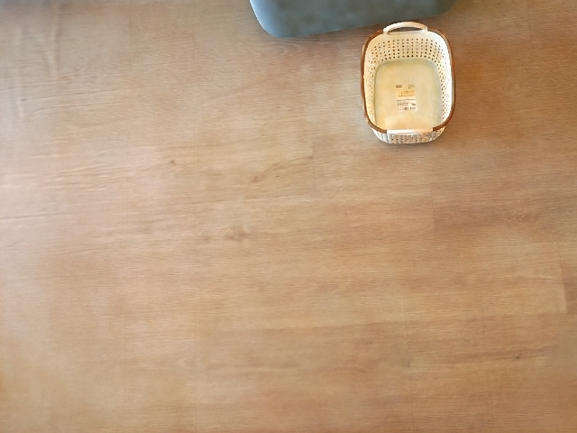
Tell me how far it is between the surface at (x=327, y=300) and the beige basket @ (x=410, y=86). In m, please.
0.63 metres
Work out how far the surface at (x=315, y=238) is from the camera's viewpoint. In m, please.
2.07 metres
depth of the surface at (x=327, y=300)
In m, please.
2.03 metres
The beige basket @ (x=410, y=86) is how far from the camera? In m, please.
2.13 metres
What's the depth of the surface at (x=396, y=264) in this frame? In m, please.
2.03 metres
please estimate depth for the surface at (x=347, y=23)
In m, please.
2.13 metres
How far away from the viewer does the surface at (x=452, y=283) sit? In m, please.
1.99 metres
